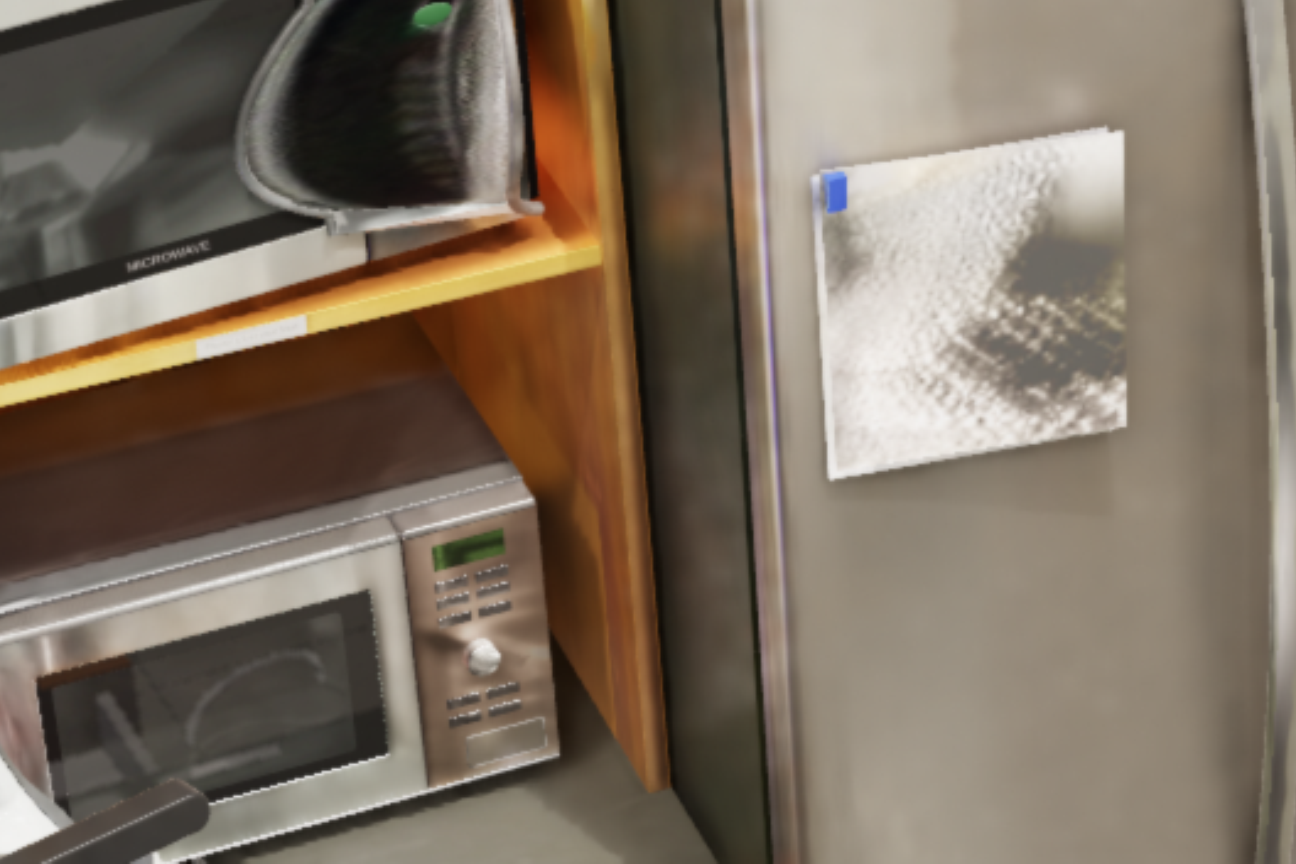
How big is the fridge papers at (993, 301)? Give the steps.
True size: about 22.2 cm
Edges: (819, 311), (1123, 294)
Size in the image = sqrt((1123 - 819)^2 + (311 - 294)^2) = 304 px
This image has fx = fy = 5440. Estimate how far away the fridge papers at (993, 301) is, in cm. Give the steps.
Depth = focal length * true size / size in the image = 5440 * 22.2 / 304 = 397.3 cm
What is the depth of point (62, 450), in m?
4.419
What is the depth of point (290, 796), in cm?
437.1
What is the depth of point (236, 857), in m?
4.399
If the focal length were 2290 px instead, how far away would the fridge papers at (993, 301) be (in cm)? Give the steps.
Depth = focal length * true size / size in the image = 2290 * 22.2 / 304 = 167.2 cm
